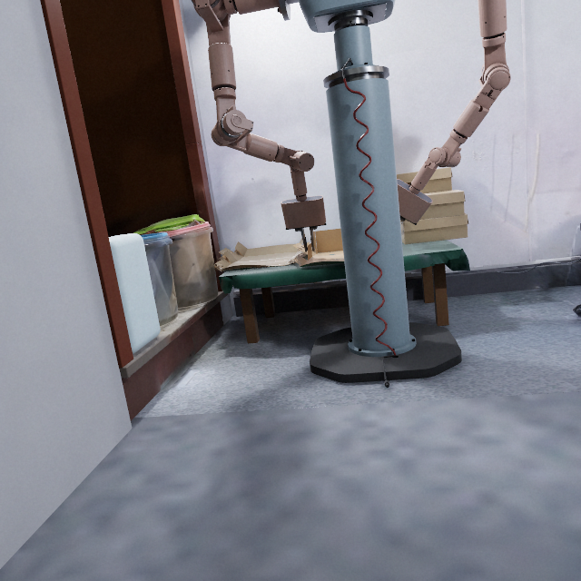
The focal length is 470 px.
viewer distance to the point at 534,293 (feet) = 6
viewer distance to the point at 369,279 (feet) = 4
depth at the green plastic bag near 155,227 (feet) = 6
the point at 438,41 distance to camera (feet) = 6
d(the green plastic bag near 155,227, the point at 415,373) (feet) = 4
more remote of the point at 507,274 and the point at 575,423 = point at 507,274
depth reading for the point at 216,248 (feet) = 7
